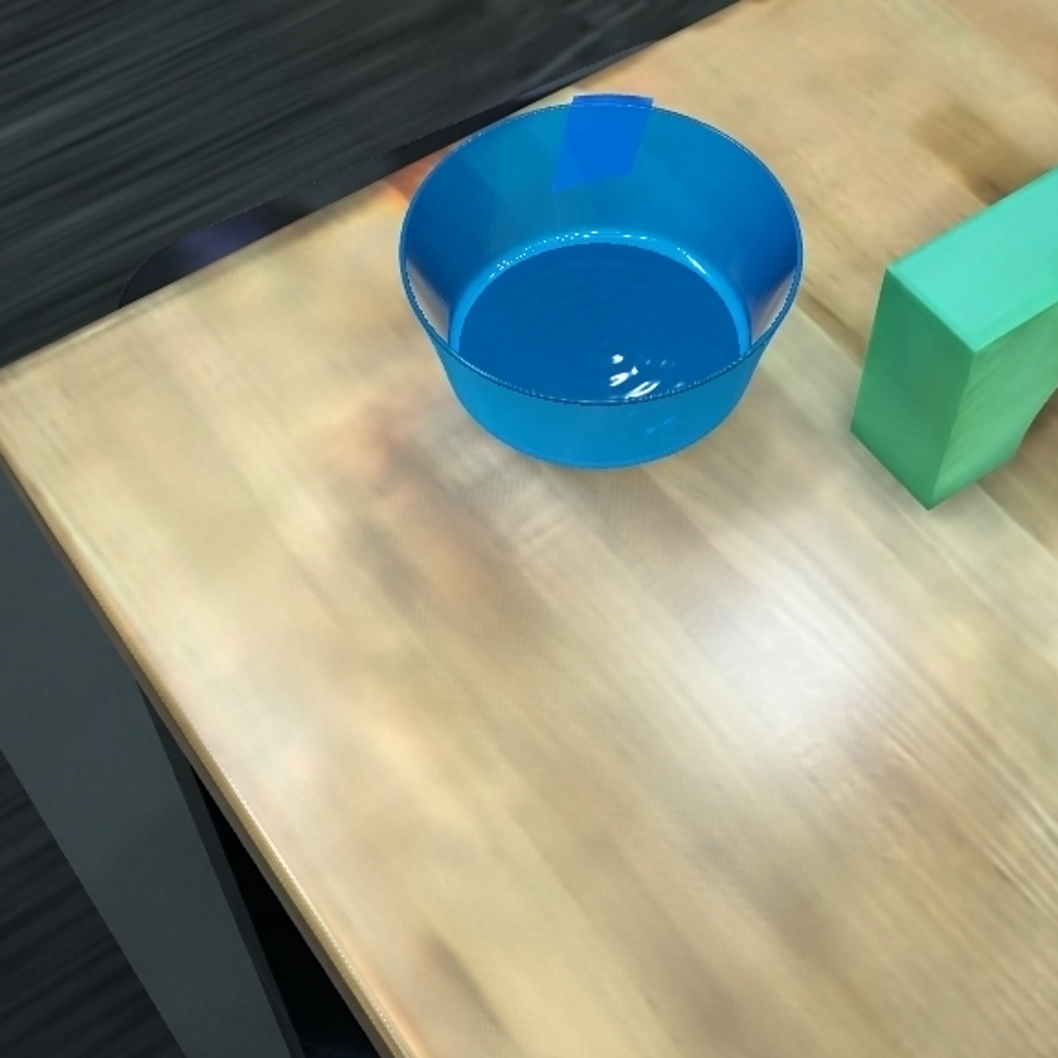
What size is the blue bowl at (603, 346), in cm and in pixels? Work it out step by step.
Physical size ≈ 11.9 cm
Edges: (529, 112), (695, 442)
Size in the image = sqrt((695 - 529)^2 + (442 - 112)^2) = 369 px
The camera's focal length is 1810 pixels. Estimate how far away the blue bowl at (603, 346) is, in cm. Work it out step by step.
Depth = focal length * physical size / size in the image = 1810 * 11.9 / 369 = 58.4 cm
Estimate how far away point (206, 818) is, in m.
0.766
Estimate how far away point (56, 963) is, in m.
1.489
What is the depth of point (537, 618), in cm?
52.2
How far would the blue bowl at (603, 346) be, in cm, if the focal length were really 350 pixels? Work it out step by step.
Depth = focal length * physical size / size in the image = 350 * 11.9 / 369 = 11.3 cm
